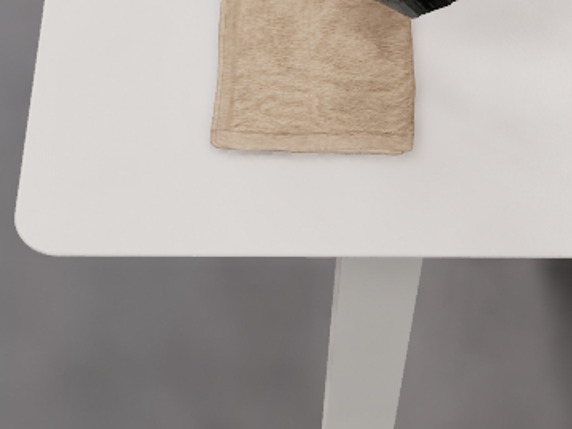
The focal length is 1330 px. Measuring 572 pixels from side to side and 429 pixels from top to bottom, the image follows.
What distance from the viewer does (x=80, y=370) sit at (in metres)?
1.843

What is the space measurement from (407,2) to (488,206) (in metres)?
0.174

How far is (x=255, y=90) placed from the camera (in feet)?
3.625

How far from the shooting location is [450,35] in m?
1.153

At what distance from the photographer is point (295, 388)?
1.834 meters

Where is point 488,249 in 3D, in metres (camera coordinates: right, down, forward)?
(0.152, 0.026, 1.022)

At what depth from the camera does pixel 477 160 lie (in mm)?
1072

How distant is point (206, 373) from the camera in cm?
184.4

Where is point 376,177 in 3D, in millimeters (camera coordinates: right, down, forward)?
(71, -29, 1060)

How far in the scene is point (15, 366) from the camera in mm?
1845

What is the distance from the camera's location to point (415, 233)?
1029 millimetres

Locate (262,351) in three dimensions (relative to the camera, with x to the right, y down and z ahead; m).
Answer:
(-0.034, 0.189, 1.867)

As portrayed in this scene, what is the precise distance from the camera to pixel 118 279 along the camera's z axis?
6.336ft
